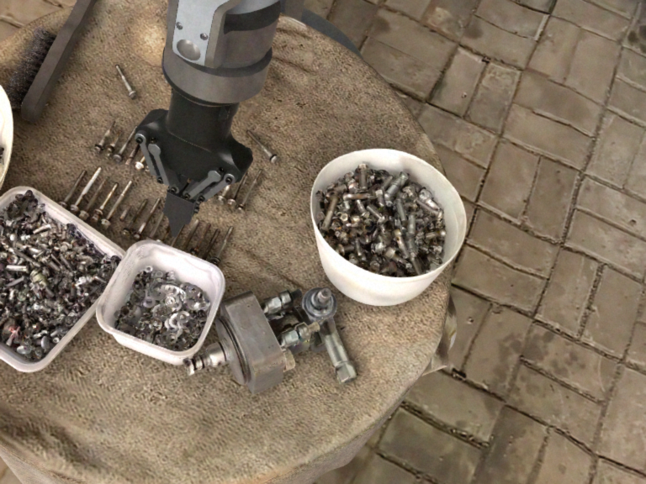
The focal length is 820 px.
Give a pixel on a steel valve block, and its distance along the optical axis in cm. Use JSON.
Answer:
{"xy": [266, 344], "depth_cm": 75.2}

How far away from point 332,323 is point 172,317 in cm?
15.9

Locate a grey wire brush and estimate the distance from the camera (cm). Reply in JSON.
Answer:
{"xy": [51, 58], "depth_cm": 88.7}

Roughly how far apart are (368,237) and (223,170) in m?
0.225

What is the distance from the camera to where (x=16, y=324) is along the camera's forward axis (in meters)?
0.768

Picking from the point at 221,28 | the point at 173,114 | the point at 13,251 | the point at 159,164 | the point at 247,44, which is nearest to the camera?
the point at 221,28

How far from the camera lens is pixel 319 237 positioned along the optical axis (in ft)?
2.578

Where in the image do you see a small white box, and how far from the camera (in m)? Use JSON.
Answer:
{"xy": [198, 272], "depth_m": 0.796}

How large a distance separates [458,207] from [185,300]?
287 millimetres

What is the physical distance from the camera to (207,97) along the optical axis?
0.568 m

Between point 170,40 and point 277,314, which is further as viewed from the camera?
point 277,314

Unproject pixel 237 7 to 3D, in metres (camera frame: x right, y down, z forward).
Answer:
(-0.054, -0.148, 0.521)

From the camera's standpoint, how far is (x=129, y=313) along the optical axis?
31.62 inches

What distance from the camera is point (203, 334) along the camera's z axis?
75.0 cm

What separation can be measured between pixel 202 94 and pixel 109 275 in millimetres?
296

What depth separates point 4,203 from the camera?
2.631ft

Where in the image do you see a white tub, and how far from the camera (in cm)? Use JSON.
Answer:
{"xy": [346, 279], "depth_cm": 81.5}

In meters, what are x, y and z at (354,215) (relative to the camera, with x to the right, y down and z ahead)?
(0.031, -0.026, 0.819)

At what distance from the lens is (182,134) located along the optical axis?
618 mm

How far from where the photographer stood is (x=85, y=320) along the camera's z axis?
2.496 feet
